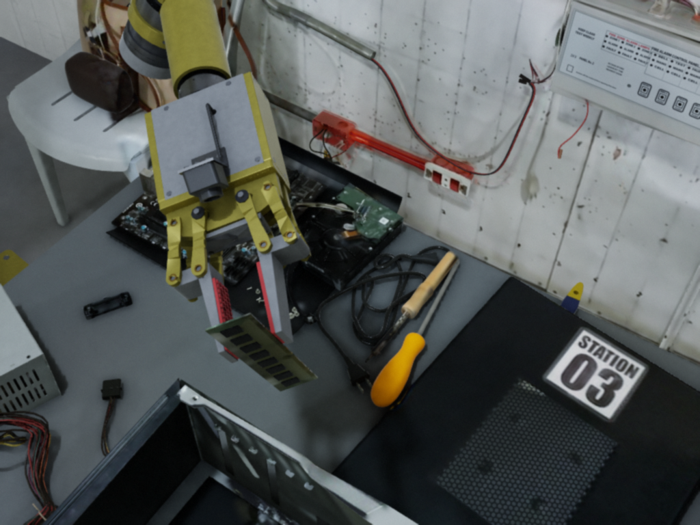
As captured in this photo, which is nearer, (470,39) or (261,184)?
(261,184)

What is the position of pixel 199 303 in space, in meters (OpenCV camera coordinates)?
(-0.194, 0.053, 1.056)

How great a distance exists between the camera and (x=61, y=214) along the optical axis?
6.883 feet

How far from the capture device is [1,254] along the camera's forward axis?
168.9cm

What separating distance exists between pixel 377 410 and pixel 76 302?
0.41 m

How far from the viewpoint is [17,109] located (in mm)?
1781

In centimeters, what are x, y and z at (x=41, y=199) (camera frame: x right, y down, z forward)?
(-82.7, -16.8, 219.2)

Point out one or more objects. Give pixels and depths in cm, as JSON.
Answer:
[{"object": "yellow screwdriver", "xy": [398, 373], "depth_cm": 95.5}, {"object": "soldering iron", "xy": [441, 272], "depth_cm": 107.3}, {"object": "black plastic bracket", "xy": [93, 310], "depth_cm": 104.1}, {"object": "brown bag", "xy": [113, 91], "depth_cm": 171.7}, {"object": "ram stick", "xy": [284, 366], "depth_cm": 58.8}]

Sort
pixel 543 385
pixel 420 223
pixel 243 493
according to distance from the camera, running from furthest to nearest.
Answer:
pixel 420 223
pixel 543 385
pixel 243 493

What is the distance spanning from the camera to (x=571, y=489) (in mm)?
884

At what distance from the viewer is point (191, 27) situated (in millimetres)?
664

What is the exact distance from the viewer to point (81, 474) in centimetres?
90.1

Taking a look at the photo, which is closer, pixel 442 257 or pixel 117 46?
pixel 442 257

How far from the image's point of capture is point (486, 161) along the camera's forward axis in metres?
1.84

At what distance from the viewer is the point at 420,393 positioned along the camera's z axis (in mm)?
960

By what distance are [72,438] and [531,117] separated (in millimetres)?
1147

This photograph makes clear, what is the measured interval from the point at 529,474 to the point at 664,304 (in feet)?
3.48

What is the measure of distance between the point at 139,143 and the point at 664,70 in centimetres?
102.6
